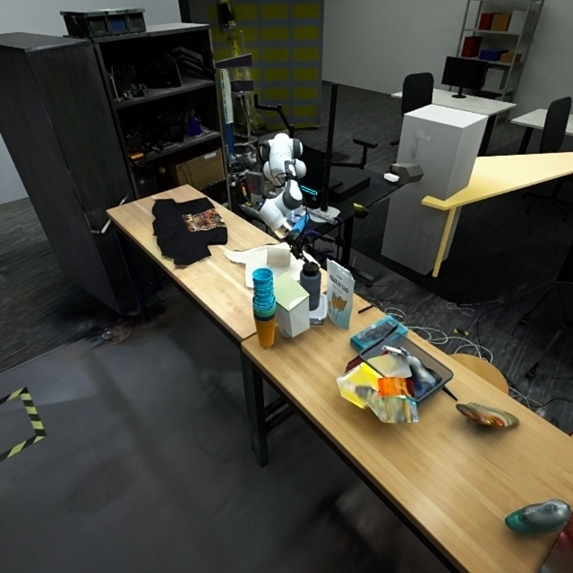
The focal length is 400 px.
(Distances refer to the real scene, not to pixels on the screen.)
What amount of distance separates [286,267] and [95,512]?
1592mm

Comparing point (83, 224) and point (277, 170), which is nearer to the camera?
point (277, 170)

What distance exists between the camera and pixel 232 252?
6.943ft

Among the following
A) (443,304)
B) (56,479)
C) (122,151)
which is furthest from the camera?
(443,304)

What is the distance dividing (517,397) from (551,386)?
269 millimetres

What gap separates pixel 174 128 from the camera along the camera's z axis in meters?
3.101

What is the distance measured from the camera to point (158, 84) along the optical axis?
290.3cm

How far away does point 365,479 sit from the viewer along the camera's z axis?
1.285 m

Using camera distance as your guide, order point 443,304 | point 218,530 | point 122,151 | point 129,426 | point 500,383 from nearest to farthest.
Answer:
point 500,383, point 218,530, point 129,426, point 122,151, point 443,304

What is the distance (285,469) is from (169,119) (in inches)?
103.55

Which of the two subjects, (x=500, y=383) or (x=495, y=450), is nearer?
(x=495, y=450)

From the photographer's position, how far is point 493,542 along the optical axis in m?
1.068

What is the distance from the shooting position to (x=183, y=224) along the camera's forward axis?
7.745 feet

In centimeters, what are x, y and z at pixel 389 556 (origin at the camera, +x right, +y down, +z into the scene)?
(48.3, 126.1, 186.9)

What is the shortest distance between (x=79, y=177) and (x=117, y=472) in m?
1.805

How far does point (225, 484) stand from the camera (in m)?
2.147

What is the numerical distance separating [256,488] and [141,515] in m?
0.589

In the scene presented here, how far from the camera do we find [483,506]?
44.86 inches

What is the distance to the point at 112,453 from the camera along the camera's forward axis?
7.548ft

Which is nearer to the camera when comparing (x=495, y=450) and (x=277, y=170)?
(x=495, y=450)

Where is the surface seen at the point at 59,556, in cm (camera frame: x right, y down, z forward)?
(-107.4, 127.8, 189.5)

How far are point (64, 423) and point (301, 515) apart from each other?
1.534 metres

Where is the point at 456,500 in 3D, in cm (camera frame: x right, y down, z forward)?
(48.9, 61.5, 115.3)
